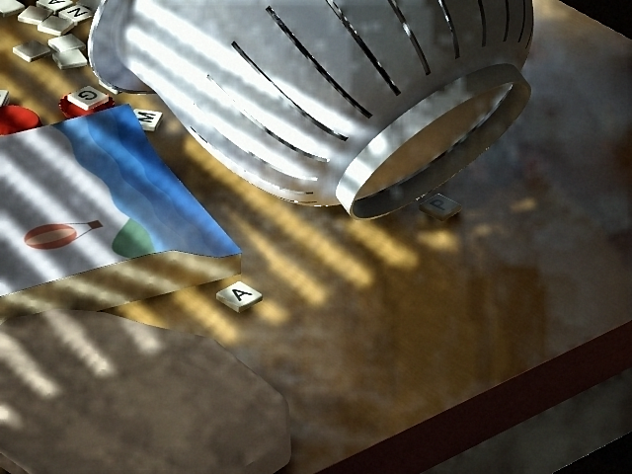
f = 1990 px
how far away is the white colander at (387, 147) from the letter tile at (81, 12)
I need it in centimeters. 37.0 centimetres.
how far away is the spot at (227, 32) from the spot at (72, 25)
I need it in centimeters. 31.5 centimetres.
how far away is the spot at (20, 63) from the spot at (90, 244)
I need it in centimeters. 26.2 centimetres.
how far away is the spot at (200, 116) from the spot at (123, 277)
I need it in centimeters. 10.0 centimetres.
